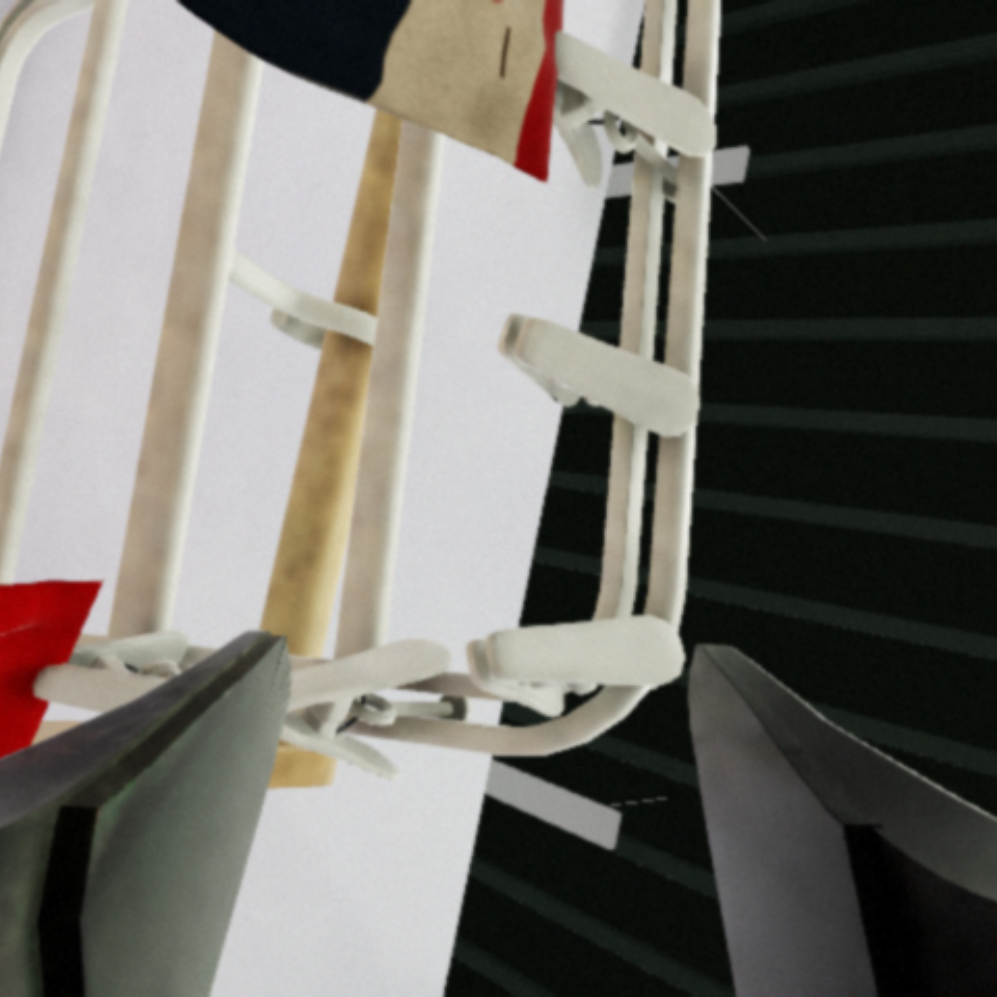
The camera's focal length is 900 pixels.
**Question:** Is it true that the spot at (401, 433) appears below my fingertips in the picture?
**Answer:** Nope.

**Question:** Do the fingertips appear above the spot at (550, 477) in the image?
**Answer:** Nope.

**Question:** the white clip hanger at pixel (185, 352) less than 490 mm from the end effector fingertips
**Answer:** Yep

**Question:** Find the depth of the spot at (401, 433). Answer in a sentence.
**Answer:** Seen from the camera, the spot at (401, 433) lies at a depth of 279 mm.

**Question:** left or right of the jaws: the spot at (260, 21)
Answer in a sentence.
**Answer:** Relative to the end effector, the spot at (260, 21) falls on the left.

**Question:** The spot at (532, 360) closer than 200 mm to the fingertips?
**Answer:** Yep

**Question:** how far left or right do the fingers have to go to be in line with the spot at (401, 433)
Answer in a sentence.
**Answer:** Measured sideways from the fingers, the position of the spot at (401, 433) is 36 mm to the left.

